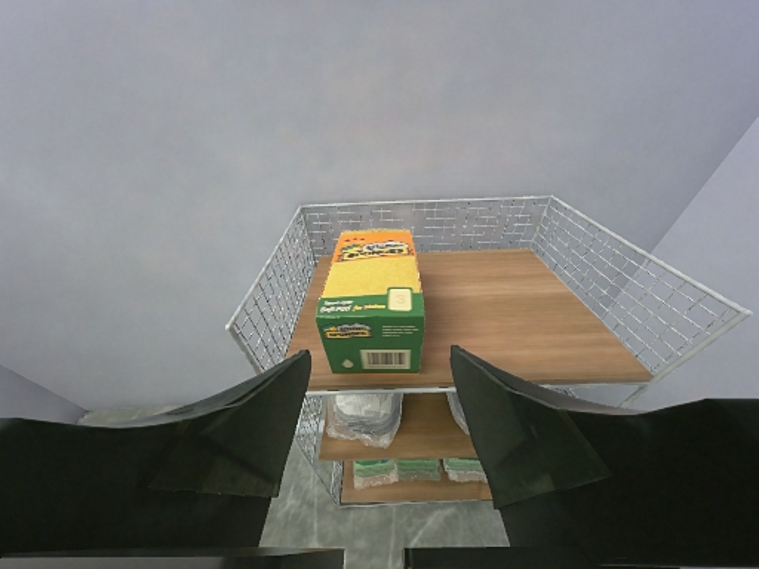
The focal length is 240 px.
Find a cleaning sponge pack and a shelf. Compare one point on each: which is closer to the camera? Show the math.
Cleaning sponge pack: at (360, 331), depth ≈ 15.6 cm
Shelf: at (528, 326), depth ≈ 22.1 cm
Compare the depths: 15.6 < 22.1
Closer to the camera: cleaning sponge pack
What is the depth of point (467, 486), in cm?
44.0
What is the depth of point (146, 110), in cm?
23.6
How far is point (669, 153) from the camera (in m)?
0.284
